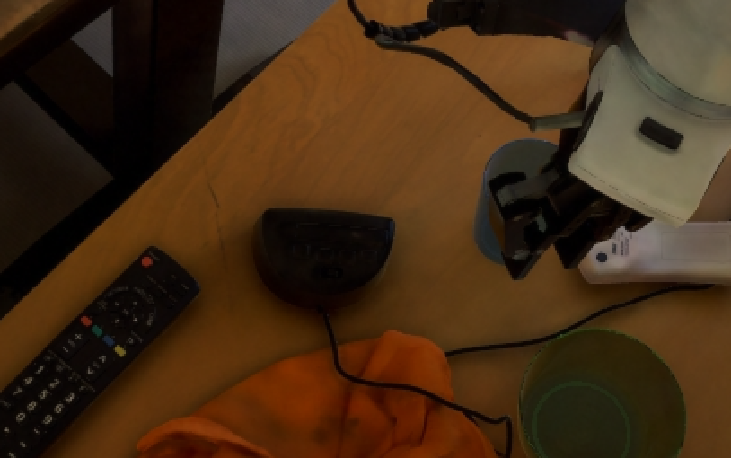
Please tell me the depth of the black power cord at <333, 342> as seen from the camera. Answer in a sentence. The black power cord at <333, 342> lies at roughly 993 mm from the camera.
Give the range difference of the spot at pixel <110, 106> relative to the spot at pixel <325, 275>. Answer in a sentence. The spot at pixel <110, 106> is more remote from the camera than the spot at pixel <325, 275> by 776 mm.
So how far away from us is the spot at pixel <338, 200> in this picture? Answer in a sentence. The depth of the spot at pixel <338, 200> is 1055 mm.
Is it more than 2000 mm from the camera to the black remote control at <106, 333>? Nope
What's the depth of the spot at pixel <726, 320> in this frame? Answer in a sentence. The z-distance from the camera to the spot at pixel <726, 320> is 1057 mm.
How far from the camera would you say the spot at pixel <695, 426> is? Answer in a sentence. The estimated depth of the spot at pixel <695, 426> from the camera is 1018 mm.
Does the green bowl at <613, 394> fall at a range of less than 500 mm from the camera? Nope
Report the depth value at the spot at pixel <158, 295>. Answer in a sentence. The camera is separated from the spot at pixel <158, 295> by 979 mm.
